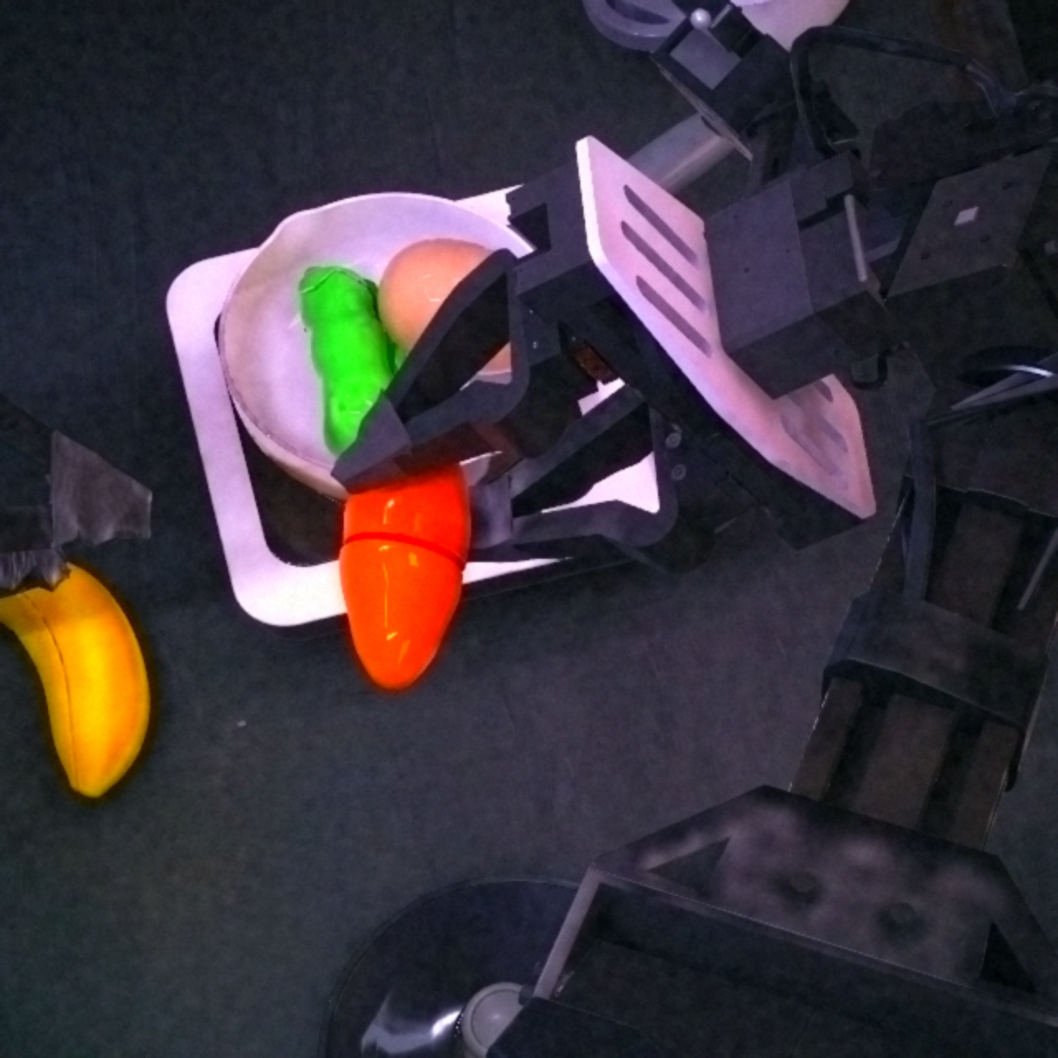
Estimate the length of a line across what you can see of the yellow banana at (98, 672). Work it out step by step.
Actual size ≈ 3.4 cm
Opposite edges: (46, 695), (141, 654)
Apparent size = √((141 - 46)² + (695 - 654)²) = 103 px
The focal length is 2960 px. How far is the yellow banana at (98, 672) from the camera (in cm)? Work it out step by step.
Depth = focal length × actual size / apparent size = 2960 × 3.4 / 103 = 97.7 cm
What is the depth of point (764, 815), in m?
0.59
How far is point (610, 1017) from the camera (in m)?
0.54
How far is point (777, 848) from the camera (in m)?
0.58
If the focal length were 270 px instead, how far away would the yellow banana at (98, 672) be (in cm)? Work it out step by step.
Depth = focal length × actual size / apparent size = 270 × 3.4 / 103 = 8.9 cm
